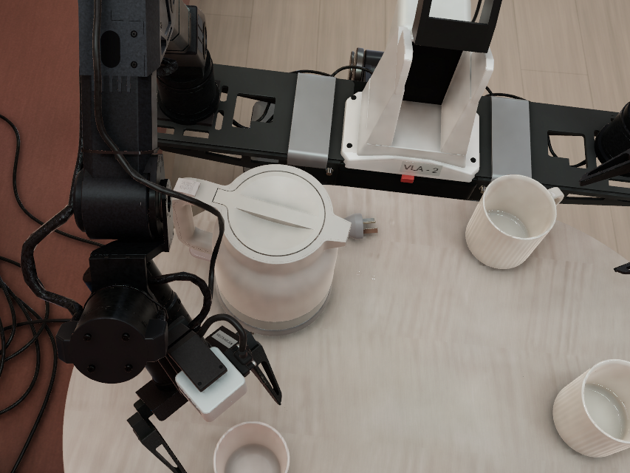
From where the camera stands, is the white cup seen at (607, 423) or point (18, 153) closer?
the white cup seen at (607, 423)
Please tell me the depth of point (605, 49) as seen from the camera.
about 2.135 m
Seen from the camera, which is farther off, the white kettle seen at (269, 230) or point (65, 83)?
point (65, 83)
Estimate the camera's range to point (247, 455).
about 0.786 m
